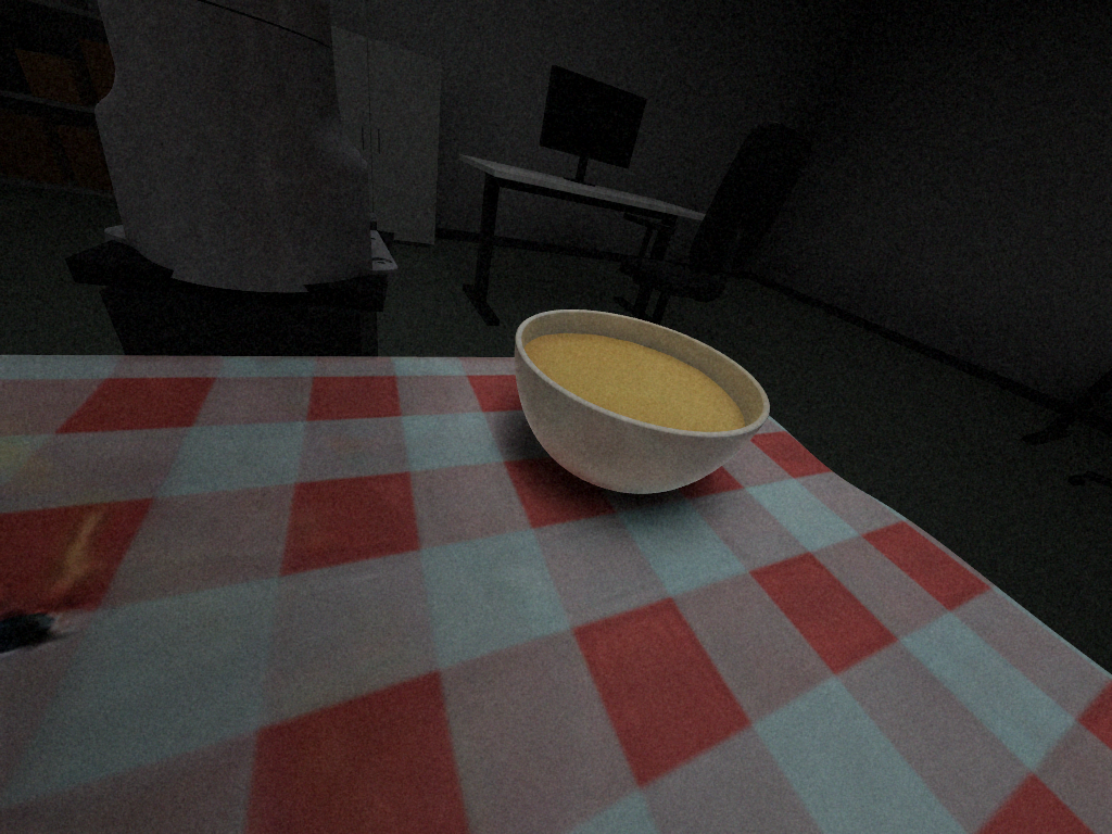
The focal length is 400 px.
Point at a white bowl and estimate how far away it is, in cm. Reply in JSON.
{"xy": [632, 452], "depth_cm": 13.9}
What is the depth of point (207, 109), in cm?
21.6
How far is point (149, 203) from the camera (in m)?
0.240
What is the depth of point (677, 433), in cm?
13.2
